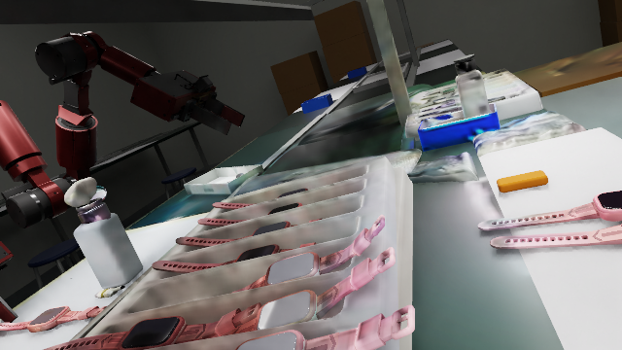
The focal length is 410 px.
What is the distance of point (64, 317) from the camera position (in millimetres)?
591

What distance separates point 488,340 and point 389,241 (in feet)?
0.382

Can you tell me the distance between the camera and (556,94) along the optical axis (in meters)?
1.253

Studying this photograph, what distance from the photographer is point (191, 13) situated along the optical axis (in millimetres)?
1168

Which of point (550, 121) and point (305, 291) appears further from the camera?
point (550, 121)

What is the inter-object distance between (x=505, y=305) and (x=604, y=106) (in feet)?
3.044

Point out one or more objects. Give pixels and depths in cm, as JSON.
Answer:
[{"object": "light grey bottle", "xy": [107, 242], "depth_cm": 63.2}, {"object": "orange block", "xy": [531, 182], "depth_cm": 49.9}, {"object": "crumpled bag", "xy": [536, 126], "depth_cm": 67.4}, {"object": "white shallow box", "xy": [214, 186], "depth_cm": 102.4}, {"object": "blue bin", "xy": [450, 132], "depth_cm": 76.8}]

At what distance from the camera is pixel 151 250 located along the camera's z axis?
0.780 m

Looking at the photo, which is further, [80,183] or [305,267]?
[80,183]

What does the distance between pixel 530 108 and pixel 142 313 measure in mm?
771

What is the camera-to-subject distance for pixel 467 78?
0.748 meters

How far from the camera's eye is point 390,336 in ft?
0.778

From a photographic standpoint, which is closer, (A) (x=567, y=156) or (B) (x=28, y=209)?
(A) (x=567, y=156)

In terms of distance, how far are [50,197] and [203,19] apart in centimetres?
68.5

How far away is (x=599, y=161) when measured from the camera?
1.668 feet

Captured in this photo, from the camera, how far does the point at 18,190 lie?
798 mm

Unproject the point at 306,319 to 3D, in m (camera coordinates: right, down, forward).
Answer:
(-0.003, 0.109, 0.307)

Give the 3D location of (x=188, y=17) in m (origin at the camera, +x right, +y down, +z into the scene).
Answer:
(-0.344, -0.440, 1.143)
